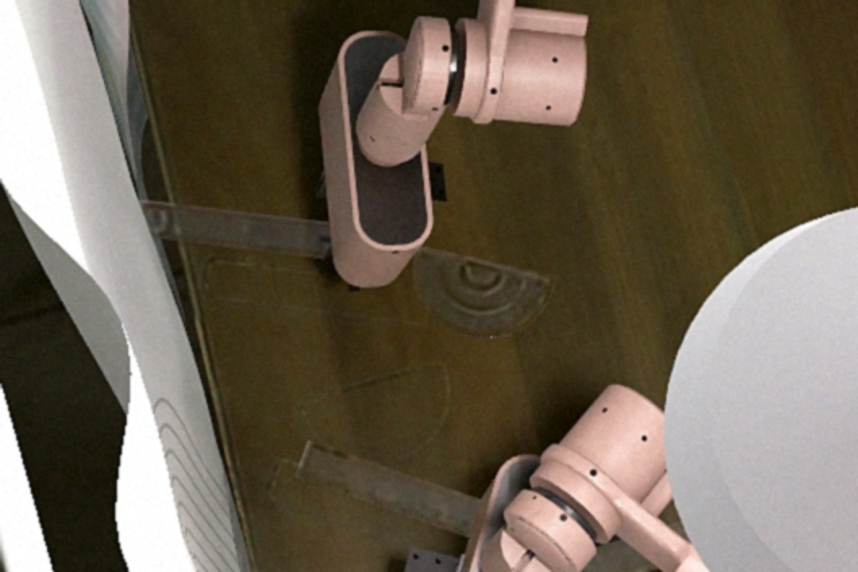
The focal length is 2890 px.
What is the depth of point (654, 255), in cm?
210.9
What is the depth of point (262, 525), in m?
2.05
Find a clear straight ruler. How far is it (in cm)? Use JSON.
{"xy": [350, 473], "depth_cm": 205.9}
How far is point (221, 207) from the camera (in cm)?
211.1
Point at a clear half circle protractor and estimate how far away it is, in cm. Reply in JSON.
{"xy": [465, 309], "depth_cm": 209.3}
